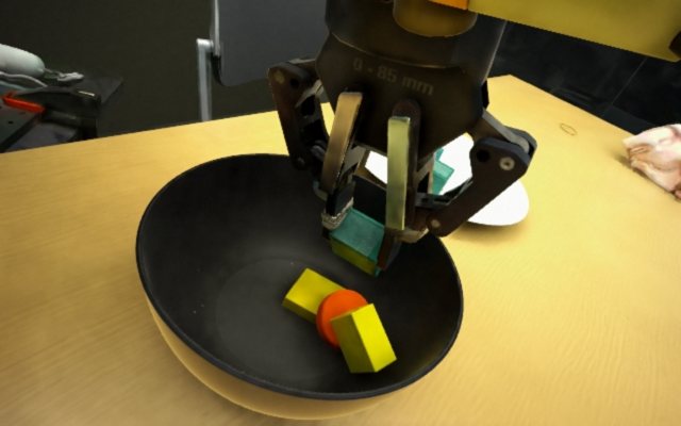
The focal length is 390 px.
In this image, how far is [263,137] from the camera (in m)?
0.41

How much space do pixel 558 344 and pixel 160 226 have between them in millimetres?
298

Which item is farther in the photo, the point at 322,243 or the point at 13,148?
the point at 13,148

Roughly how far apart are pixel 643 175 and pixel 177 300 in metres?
0.85

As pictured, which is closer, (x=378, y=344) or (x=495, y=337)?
(x=378, y=344)

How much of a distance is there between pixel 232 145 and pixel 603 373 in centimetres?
37.1

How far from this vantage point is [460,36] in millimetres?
137

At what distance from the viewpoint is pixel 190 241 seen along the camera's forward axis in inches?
9.40

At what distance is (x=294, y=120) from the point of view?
8.30 inches

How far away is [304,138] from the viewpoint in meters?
0.23

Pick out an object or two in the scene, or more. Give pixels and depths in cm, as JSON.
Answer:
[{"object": "green block", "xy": [358, 239], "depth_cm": 23.8}, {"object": "orange disc", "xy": [324, 315], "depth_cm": 22.6}, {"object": "yellow block", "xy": [358, 339], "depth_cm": 20.4}]

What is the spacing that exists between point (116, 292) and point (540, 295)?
1.085ft

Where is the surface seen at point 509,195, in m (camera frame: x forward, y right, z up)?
(0.454, 0.198, 0.021)

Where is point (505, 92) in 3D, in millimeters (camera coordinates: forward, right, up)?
(931, 399, 291)

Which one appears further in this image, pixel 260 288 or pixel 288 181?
pixel 288 181

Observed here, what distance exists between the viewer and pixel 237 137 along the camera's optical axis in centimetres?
39.7

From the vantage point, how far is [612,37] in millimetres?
62

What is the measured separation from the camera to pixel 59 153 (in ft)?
0.98
